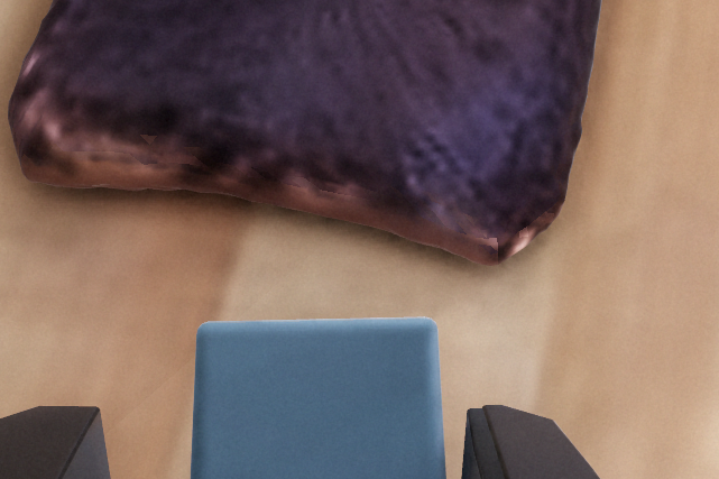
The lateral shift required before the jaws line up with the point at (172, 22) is 25 millimeters left.
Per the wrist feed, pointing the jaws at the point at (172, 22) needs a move up.
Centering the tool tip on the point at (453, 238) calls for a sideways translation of 27 millimeters right.
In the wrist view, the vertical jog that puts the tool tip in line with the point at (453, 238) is 5 millimeters up.
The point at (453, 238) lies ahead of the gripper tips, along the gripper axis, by 52 millimeters.
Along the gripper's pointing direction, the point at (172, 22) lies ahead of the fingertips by 76 millimeters.
